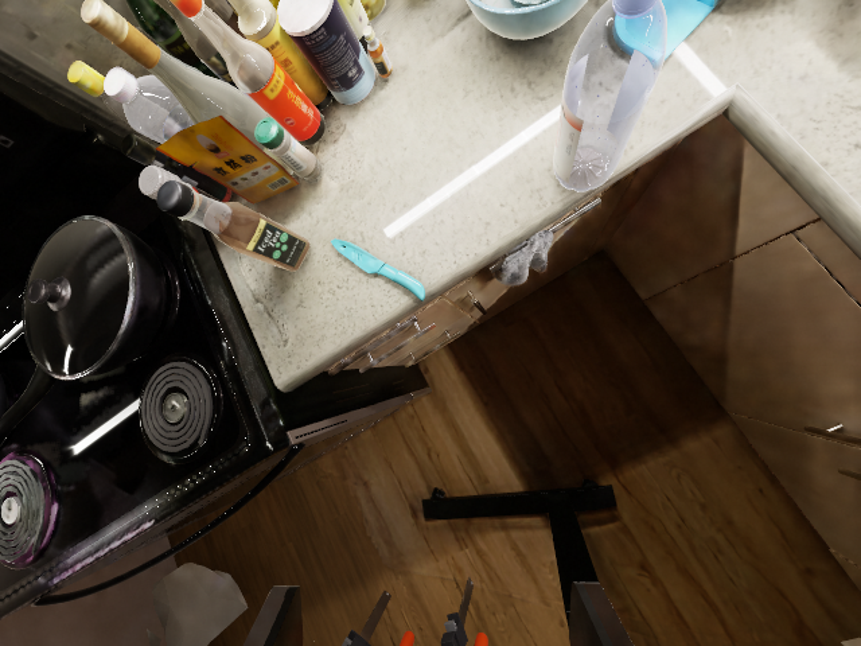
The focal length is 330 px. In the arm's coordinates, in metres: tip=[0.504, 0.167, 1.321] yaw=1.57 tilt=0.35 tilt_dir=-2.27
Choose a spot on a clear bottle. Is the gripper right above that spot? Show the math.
Clear bottle: at (611, 67)
Spot straight below the gripper: (516, 374)
Error right in the image ≈ 0.104 m
Error up in the image ≈ 0.308 m
Image right, in the arm's axes = (cos(yaw), sin(yaw)) = (cos(1.57), sin(1.57)) = (0.001, 1.000)
Image up, in the arm's axes = (-sin(yaw), cos(yaw)) = (-1.000, 0.001)
Move = error right × image right + error up × image up = 0.104 × (0.001, 1.000) + 0.308 × (-1.000, 0.001) = (-0.308, 0.104) m
New position = tip + move = (0.504, 0.167) + (-0.308, 0.104) = (0.196, 0.271) m
Length of the move = √((-0.308)² + 0.104²) = 0.325 m
Lined up (within 0.02 m)? 0.325 ≥ 0.02, so no
